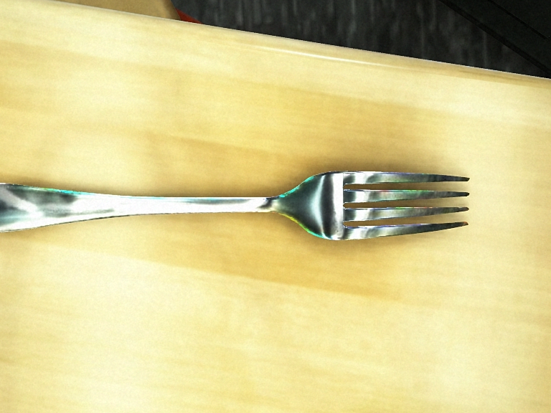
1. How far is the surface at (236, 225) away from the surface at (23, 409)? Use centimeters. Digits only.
12.0
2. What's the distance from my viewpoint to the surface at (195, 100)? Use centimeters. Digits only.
27.1
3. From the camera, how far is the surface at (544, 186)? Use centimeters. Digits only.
27.7
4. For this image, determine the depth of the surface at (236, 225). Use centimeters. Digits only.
27.5
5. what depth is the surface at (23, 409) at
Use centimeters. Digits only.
27.7
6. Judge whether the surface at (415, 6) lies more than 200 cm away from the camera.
no
